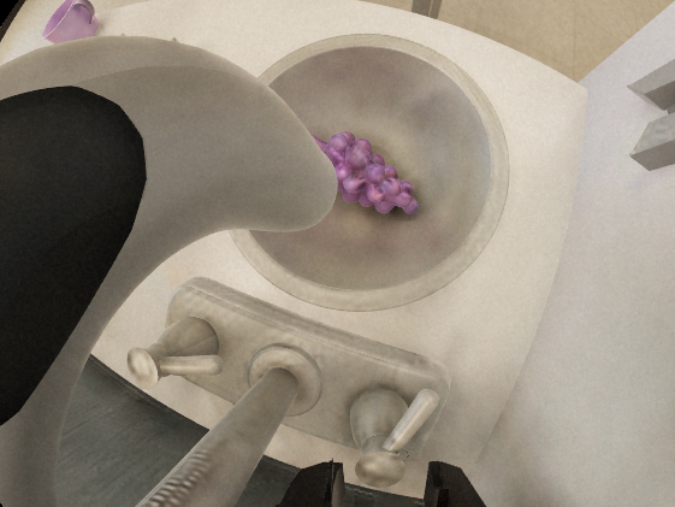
Point (584,316) lies to the gripper's right.
Measured along the approach axis, the fingertips are short of point (448,347) by 6.3 cm.
The tap handle @ (372,432) lies roughly 2.0 cm from the fingertips.
For the jaws to reach point (528,406), they need to travel 7.5 cm to the right, 0.3 cm up and 3.7 cm forward.
